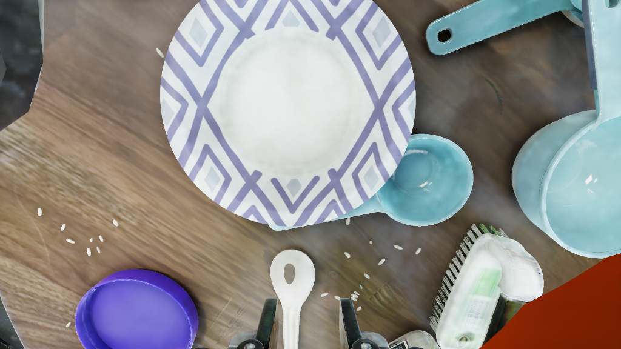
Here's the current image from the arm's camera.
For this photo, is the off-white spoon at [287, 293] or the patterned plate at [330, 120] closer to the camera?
The patterned plate is in front.

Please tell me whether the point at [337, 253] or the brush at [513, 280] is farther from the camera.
Probably the point at [337, 253].

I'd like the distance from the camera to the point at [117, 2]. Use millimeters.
Depth: 201 millimeters.

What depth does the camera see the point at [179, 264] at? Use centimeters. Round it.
Estimated at 25 centimeters.

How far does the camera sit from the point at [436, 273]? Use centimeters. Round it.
Around 26 centimeters.

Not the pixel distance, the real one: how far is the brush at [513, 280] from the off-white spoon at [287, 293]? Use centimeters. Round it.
They're about 16 centimeters apart.

